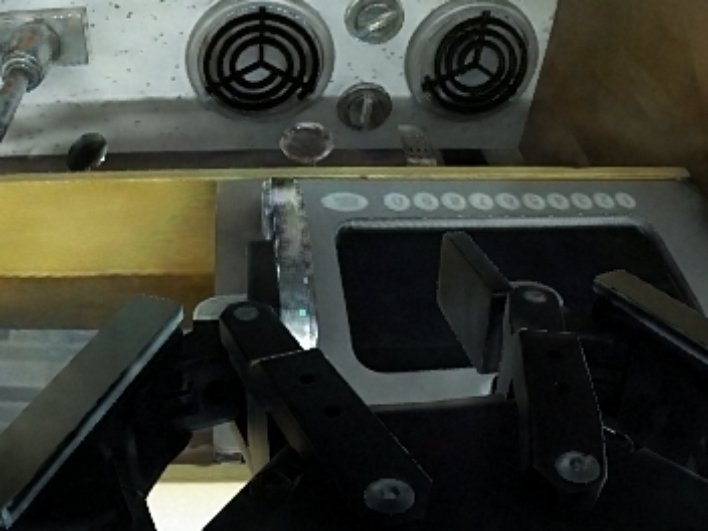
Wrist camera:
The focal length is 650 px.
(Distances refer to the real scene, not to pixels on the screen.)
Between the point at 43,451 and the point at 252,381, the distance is 39 millimeters.
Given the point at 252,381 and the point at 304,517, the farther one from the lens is the point at 252,381.
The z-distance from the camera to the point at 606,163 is 510 millimeters.
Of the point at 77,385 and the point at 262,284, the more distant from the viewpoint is the point at 262,284.
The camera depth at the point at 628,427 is 126 millimeters.
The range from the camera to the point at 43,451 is 76 millimeters.
